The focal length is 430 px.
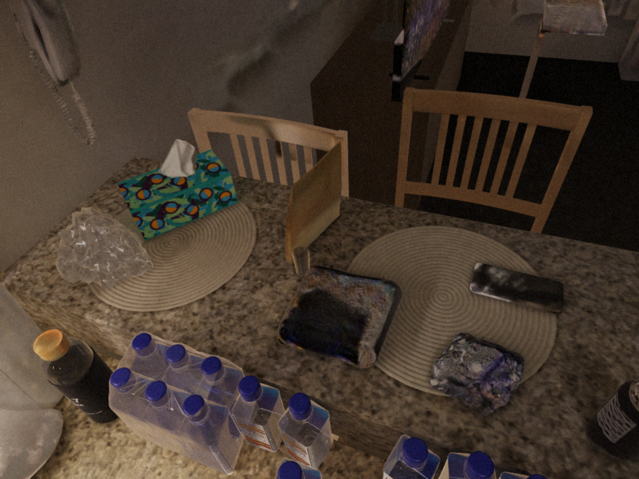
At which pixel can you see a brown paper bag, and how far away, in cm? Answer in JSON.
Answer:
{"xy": [319, 209], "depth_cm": 83.4}

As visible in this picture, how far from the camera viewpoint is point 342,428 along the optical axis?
0.709m

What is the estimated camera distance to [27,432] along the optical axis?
0.696m

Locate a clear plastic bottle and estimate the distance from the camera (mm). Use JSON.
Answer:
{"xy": [306, 426], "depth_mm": 595}

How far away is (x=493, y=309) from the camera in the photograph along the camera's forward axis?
0.728 meters

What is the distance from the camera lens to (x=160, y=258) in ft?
2.860

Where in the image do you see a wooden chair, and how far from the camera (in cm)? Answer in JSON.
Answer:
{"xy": [447, 102], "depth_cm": 111.6}

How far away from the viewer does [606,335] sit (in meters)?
0.685

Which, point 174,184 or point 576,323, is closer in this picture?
point 576,323

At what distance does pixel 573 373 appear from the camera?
645mm

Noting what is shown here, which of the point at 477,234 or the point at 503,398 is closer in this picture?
the point at 503,398

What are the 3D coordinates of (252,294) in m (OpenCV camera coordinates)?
(-0.125, 0.103, 0.794)

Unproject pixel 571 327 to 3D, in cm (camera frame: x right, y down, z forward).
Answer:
(41.4, 14.5, 69.8)

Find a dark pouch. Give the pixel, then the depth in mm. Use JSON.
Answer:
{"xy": [329, 303], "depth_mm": 707}

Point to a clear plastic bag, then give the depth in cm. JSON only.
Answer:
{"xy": [80, 258], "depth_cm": 79.4}

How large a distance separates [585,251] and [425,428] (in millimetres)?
479

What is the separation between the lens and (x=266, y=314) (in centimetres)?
76.1

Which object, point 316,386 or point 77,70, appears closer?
point 316,386

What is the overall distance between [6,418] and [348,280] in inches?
23.44

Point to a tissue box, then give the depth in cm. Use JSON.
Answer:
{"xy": [173, 196], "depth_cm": 88.0}

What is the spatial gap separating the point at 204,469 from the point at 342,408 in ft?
0.866

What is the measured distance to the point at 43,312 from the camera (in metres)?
0.873

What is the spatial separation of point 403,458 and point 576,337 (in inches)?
14.19
